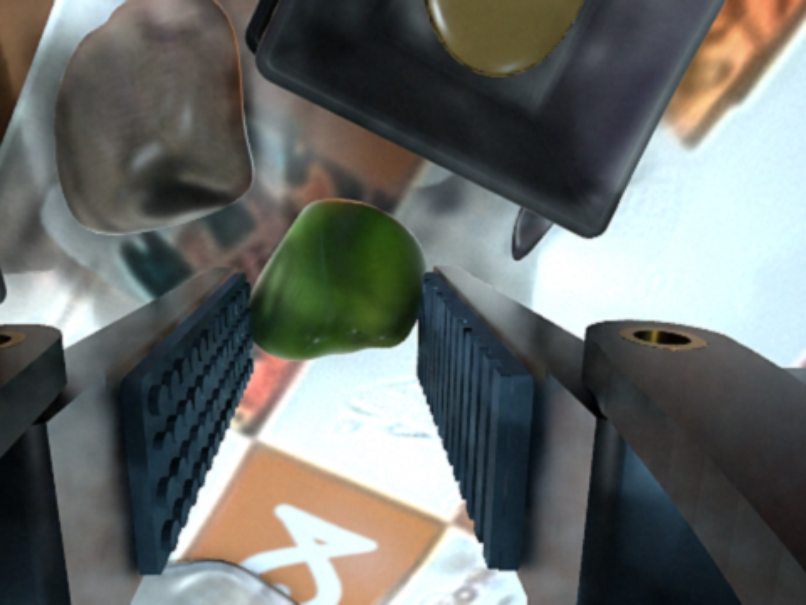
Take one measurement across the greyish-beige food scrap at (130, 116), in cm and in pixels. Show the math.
True size ≈ 3.9 cm
Endpoints: (54, 126), (243, 102)
Size in the image = √((243 − 54)² + (126 − 102)²) = 191 px
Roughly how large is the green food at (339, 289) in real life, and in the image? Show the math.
True size ≈ 3.1 cm
Endpoints: (272, 255), (413, 326)
Size in the image = √((413 − 272)² + (326 − 255)²) = 158 px
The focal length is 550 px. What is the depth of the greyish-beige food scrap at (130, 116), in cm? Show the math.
Distance = focal length × true size ÷ size in the image = 550 × 3.9 ÷ 191 = 11.2 cm
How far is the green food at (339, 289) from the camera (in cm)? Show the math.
Distance = focal length × true size ÷ size in the image = 550 × 3.1 ÷ 158 = 10.8 cm
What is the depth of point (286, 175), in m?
0.13
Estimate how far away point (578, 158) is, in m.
0.10
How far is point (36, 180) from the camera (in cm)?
12.2
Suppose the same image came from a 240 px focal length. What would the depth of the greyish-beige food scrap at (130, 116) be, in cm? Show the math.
Distance = focal length × true size ÷ size in the image = 240 × 3.9 ÷ 191 = 4.9 cm
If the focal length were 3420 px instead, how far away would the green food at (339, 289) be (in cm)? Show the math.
Distance = focal length × true size ÷ size in the image = 3420 × 3.1 ÷ 158 = 67.1 cm
